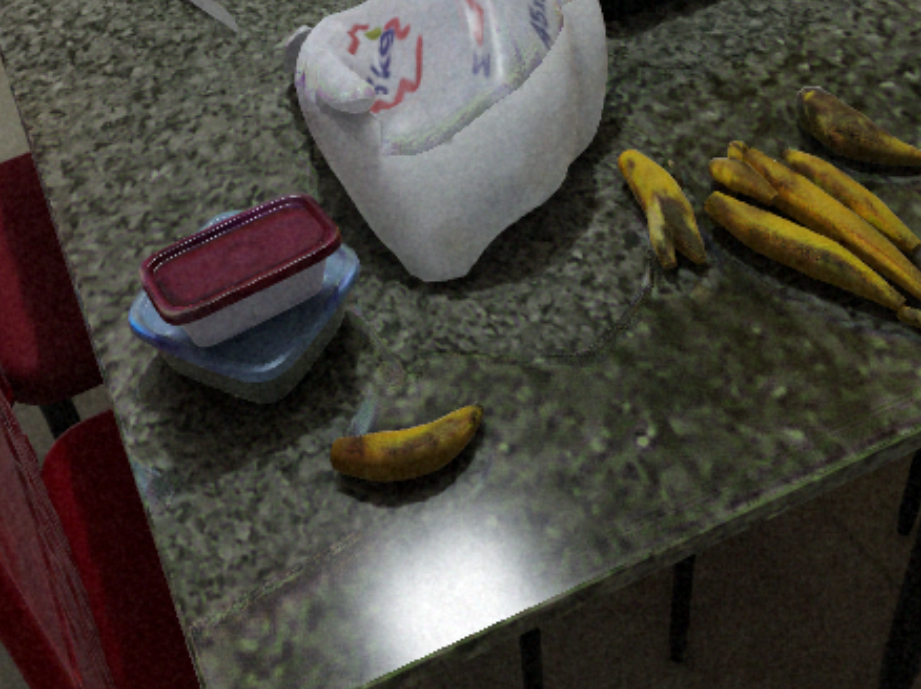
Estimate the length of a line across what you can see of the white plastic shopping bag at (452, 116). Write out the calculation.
Physical size ~ 22.6 cm
Endpoints: (336, 174), (605, 40)
Apparent size = sqrt((605 - 336)**2 + (174 - 40)**2) = 301 px
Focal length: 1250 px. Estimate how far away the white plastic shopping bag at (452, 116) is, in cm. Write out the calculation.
Distance = focal length * physical size / apparent size = 1250 * 22.6 / 301 = 93.9 cm
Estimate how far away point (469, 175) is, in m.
0.830
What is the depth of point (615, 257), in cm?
85.8
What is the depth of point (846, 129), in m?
0.890
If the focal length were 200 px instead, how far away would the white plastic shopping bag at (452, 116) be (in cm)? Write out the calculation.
Distance = focal length * physical size / apparent size = 200 * 22.6 / 301 = 15.0 cm
